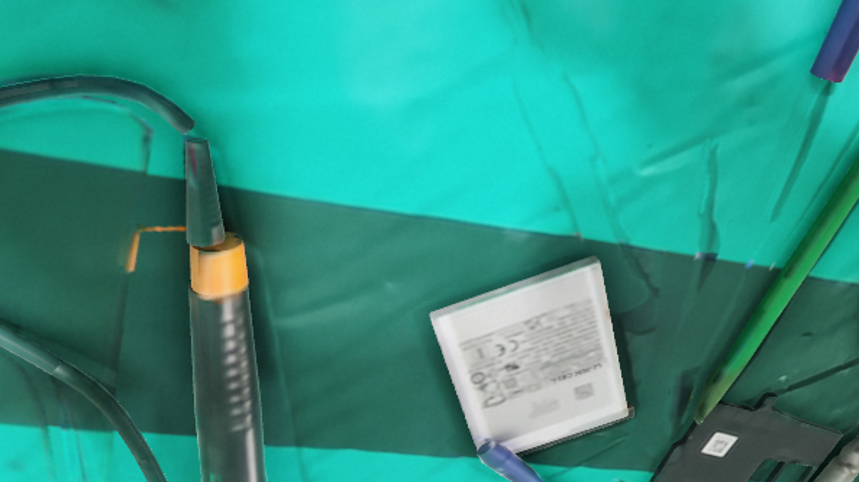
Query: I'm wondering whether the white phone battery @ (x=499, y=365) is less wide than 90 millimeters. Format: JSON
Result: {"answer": true}
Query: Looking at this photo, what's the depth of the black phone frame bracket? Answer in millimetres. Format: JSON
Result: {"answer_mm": 289}
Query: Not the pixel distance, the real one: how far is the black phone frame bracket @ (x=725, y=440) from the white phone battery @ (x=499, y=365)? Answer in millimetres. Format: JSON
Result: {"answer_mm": 99}
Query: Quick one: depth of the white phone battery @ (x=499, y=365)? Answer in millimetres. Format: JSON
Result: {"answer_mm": 253}
